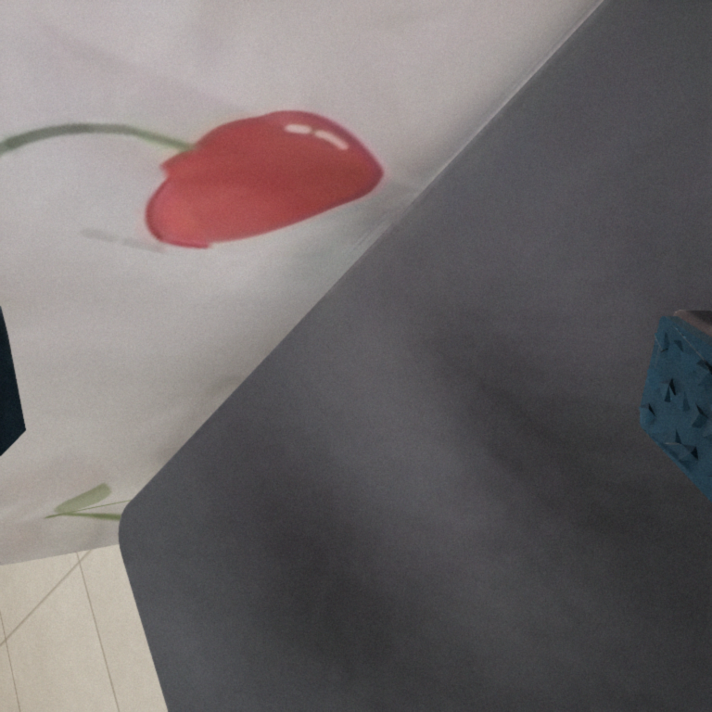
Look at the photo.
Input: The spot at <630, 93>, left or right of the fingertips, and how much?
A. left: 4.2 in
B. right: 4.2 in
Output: B
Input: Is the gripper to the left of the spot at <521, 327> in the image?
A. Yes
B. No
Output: A
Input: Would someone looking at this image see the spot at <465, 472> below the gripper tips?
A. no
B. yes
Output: B
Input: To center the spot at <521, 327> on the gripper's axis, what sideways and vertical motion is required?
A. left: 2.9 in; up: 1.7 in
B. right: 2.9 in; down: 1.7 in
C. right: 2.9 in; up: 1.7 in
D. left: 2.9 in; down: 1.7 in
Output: B
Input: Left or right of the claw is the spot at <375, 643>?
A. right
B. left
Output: A
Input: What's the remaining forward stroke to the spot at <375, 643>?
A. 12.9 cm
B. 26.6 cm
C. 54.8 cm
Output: A
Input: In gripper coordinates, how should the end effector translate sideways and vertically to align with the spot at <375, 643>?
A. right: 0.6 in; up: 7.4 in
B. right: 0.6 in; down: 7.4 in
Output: B
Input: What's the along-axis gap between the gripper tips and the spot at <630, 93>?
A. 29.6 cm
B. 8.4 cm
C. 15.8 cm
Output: C
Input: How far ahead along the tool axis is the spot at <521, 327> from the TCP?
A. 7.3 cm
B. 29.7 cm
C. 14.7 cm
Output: C
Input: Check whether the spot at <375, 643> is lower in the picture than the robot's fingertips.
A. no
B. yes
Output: B
